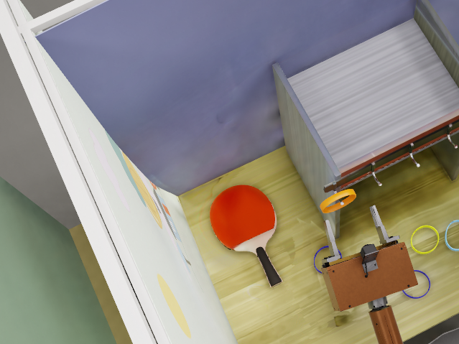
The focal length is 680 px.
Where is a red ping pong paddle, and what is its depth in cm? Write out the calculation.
Position in the image: (232, 224)
Edges: (237, 251), (275, 213)
Apparent size = sqrt((275 - 237)^2 + (251 - 213)^2) = 54 px
True size: about 12.6 cm
Distance from the camera = focal length * true size / apparent size = 680 * 12.6 / 54 = 158.7 cm
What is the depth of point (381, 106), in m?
1.31
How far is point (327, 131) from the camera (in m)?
1.30
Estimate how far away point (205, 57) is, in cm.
112.4
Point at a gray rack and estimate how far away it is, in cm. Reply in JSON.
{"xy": [419, 57], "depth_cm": 133.6}
